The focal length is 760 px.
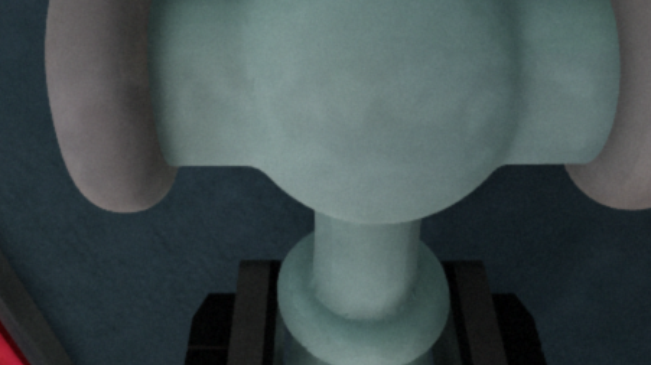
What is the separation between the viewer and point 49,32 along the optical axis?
0.08 m

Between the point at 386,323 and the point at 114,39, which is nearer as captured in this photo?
the point at 114,39

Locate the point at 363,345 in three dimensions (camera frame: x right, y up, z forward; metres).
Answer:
(0.005, -0.023, 0.111)

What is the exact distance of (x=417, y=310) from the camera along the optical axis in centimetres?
11.4

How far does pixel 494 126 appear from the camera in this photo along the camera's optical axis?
0.260 ft

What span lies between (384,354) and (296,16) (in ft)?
0.18

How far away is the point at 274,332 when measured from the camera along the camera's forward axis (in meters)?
0.12

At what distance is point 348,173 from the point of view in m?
0.08

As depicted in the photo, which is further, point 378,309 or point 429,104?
point 378,309

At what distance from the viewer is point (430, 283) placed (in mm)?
118

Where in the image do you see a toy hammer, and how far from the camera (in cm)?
(618, 84), 8.2 cm

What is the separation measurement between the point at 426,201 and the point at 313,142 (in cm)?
1.5

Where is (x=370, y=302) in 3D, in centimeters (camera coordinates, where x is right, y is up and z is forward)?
(0.6, -1.7, 11.1)

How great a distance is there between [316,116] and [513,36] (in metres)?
0.02

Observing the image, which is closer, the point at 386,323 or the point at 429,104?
the point at 429,104

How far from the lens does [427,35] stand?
7.5cm

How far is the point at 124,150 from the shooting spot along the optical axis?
3.13 inches

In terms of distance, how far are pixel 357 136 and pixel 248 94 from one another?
13 mm
